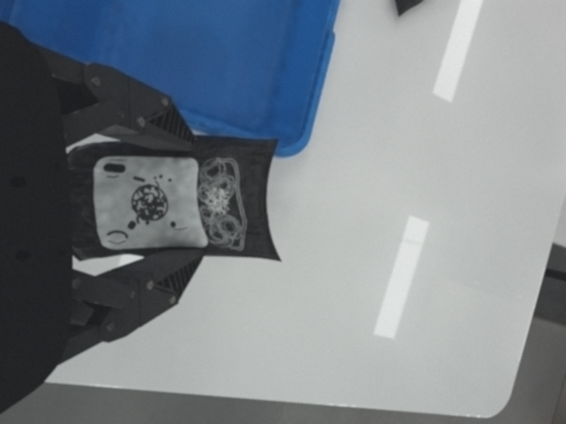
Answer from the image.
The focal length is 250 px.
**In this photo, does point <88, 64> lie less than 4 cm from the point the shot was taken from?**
No

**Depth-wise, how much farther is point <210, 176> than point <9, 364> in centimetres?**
10.6 cm

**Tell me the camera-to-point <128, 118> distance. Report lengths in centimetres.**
10.6 cm

